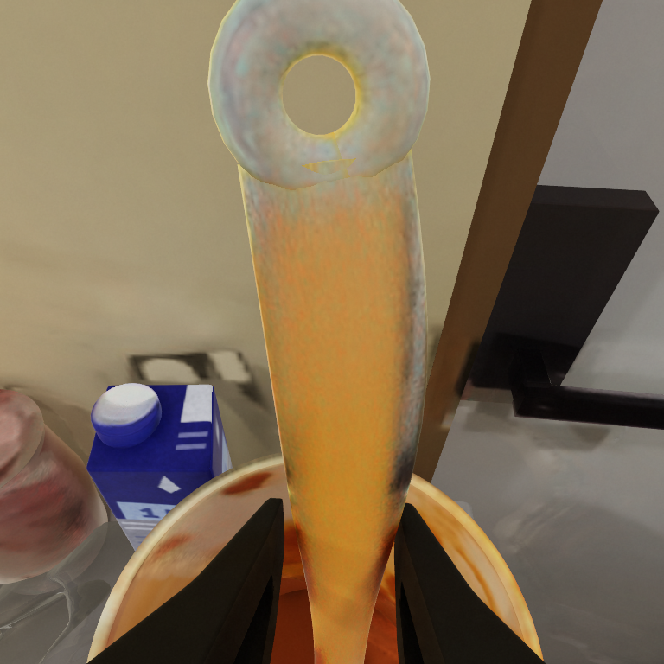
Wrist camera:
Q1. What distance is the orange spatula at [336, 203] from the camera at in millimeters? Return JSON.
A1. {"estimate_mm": 56}

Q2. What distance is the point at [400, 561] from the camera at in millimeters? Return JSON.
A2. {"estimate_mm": 96}

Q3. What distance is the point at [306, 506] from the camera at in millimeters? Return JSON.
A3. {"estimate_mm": 90}

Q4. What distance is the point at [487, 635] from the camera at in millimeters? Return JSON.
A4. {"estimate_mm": 63}

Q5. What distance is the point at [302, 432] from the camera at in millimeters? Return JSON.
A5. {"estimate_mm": 79}

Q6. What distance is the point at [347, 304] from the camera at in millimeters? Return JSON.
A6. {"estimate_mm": 63}

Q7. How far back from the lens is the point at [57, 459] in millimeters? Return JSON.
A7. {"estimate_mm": 331}

